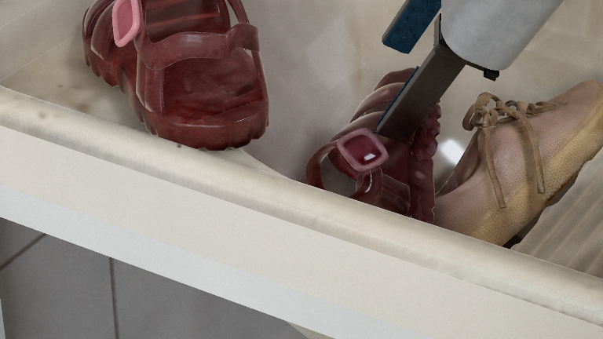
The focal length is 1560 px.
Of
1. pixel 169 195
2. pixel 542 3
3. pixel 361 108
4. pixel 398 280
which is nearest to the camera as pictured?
pixel 398 280

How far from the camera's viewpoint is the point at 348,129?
959 millimetres

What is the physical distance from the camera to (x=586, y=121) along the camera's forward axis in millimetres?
987

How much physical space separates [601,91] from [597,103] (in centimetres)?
1.6

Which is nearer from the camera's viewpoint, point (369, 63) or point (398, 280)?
point (398, 280)

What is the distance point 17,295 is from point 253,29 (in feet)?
0.872

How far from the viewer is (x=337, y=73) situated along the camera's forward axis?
1.040 meters

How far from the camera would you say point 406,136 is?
3.041 feet

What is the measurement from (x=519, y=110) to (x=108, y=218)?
34.3 cm

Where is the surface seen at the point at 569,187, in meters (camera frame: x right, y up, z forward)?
(0.179, -0.012, 1.041)

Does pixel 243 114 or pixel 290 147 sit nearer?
pixel 243 114

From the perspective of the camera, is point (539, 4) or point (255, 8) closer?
point (539, 4)

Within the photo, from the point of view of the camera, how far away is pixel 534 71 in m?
1.077

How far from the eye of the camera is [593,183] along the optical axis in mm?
897

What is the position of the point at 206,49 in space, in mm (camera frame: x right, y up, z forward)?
(-45, 58, 745)

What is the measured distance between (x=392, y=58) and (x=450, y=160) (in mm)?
80

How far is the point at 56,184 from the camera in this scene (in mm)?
771

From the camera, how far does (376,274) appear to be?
2.248ft

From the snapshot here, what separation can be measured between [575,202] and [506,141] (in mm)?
104

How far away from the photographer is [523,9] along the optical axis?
31.58 inches

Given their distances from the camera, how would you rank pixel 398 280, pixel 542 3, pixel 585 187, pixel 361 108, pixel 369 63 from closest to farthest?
1. pixel 398 280
2. pixel 542 3
3. pixel 585 187
4. pixel 361 108
5. pixel 369 63

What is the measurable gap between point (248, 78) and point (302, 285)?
133 mm

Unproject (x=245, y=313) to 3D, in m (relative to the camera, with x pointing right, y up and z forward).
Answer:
(-0.043, -0.111, 1.205)
